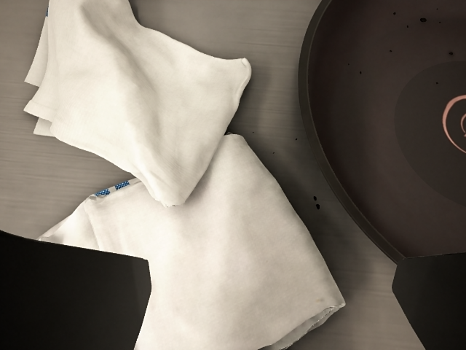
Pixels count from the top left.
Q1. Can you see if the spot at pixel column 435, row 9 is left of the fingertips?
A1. No

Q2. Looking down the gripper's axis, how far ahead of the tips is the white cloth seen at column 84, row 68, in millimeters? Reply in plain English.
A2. For the fingertips to be even with the white cloth seen at column 84, row 68, the arm must advance 181 mm.

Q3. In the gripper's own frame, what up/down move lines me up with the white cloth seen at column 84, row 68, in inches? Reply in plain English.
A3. The up/down offset of the white cloth seen at column 84, row 68 from the tool axis, in the tool frame, is 1.1 in up.

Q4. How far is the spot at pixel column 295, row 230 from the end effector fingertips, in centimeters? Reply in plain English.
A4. Right now, the spot at pixel column 295, row 230 is 13.8 cm from the gripper tips.

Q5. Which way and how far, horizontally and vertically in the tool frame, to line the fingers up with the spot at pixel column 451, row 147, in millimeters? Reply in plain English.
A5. Aligning the claw with the spot at pixel column 451, row 147 in the gripper's frame takes 164 mm to the right and 35 mm down.

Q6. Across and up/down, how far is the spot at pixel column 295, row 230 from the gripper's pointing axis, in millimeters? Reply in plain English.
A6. To center the spot at pixel column 295, row 230 on the tool axis, the gripper moves 30 mm to the right and 67 mm down.

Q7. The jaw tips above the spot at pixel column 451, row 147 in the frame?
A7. No.

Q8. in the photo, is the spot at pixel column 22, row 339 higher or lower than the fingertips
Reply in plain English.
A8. In the photo, the spot at pixel column 22, row 339 appears lower than the fingertips.

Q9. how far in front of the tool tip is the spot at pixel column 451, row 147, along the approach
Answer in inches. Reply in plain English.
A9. The spot at pixel column 451, row 147 lies ahead of the gripper tips, along the gripper axis, by 7.3 in.

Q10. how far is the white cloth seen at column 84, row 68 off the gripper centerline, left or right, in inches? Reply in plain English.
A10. The side-to-side move that centers the gripper on the white cloth seen at column 84, row 68 is 4.6 in to the left.

